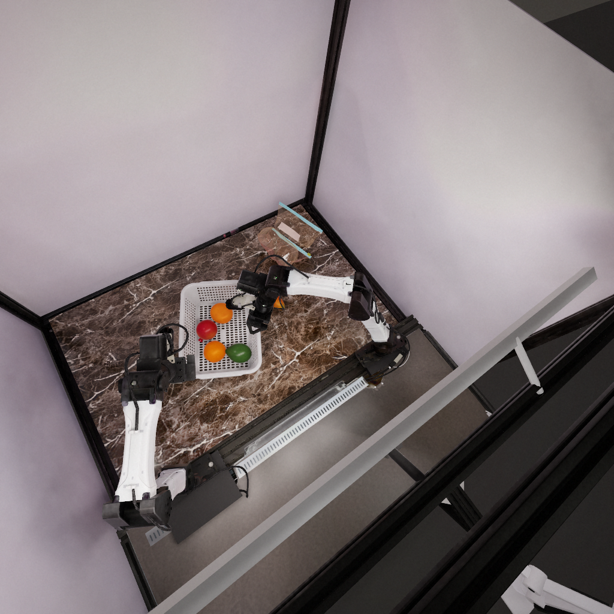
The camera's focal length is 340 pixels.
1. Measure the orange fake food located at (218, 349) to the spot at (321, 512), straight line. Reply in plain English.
It's about 61.4 cm.
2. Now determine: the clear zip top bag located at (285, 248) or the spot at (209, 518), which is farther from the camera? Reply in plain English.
Farther: the clear zip top bag located at (285, 248)
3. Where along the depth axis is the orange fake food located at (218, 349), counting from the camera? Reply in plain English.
It's 116.2 cm away.
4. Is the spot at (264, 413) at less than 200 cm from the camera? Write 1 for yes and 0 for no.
1
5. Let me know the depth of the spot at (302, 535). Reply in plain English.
It's about 102.8 cm away.
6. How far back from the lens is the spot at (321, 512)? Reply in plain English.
Estimated at 105.9 cm.
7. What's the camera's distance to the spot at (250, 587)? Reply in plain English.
About 96.2 cm from the camera.
